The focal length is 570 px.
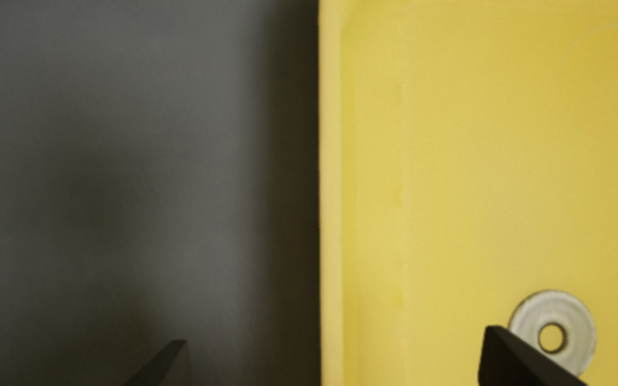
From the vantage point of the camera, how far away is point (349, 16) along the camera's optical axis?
178 mm

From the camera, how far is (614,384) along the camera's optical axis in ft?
0.640

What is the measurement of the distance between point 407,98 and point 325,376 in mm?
103

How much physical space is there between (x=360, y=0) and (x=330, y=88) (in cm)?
7.4

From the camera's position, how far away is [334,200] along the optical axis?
0.116 m

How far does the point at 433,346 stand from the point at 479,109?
80 millimetres

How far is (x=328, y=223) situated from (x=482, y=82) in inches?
4.04

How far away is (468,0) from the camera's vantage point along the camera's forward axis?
191 millimetres

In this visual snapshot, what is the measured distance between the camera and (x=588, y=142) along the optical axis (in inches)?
7.75

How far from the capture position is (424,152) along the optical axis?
18.7cm

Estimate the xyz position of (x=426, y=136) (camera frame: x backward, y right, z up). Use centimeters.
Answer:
(-18.7, 3.9, 1.8)

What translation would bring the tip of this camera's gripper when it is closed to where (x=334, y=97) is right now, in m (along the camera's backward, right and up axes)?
(-0.005, 0.000, 0.052)

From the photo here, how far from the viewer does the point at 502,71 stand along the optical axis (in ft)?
0.632

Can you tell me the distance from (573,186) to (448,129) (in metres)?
0.049

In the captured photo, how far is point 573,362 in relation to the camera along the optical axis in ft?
0.627

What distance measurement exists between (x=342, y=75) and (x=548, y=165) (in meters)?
0.077

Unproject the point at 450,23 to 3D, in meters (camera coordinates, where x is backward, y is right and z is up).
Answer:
(-0.190, 0.047, 0.057)

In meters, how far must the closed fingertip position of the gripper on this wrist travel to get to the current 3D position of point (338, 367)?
0.004

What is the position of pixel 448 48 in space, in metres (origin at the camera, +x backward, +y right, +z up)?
(-0.190, 0.046, 0.048)

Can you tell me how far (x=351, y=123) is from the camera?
183mm

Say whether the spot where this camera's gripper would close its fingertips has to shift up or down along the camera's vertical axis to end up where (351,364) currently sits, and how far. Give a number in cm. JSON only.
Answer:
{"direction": "down", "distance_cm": 2.2}
